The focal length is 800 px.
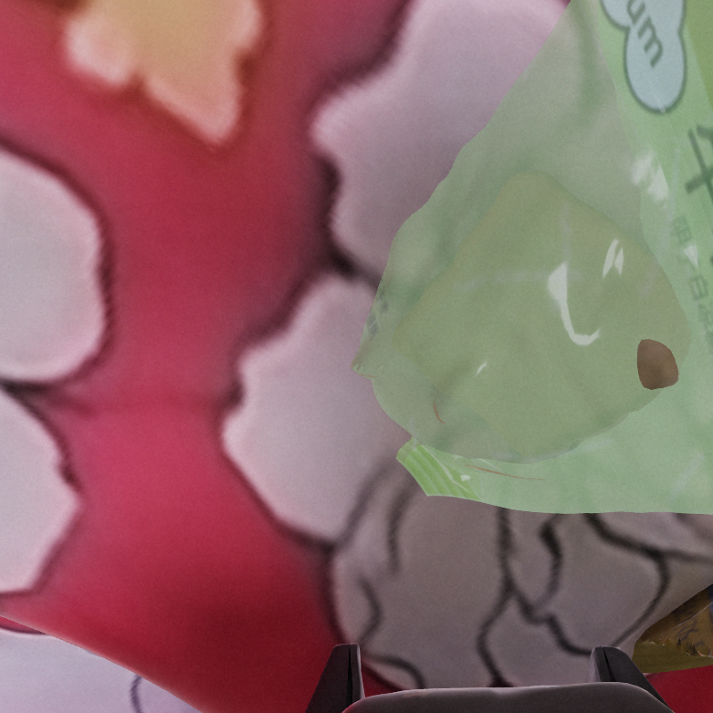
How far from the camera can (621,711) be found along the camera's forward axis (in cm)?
6.5

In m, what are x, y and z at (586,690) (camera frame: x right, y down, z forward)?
(0.020, 0.029, 0.068)

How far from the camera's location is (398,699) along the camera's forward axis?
6.9 centimetres

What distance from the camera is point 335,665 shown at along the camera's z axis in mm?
101

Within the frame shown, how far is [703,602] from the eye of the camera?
0.114m

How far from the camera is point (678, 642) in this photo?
0.367ft

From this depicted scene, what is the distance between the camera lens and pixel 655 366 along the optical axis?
7.7 cm

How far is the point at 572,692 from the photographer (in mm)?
68

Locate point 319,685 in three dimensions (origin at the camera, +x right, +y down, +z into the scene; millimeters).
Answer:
(-4, 40, 97)

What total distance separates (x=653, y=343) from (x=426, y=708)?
0.040 m

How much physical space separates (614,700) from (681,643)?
5.2cm

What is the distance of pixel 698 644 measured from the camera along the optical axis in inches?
4.29

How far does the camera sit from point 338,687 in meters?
0.096

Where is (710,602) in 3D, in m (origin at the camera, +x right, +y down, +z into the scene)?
(0.051, 0.035, 0.113)
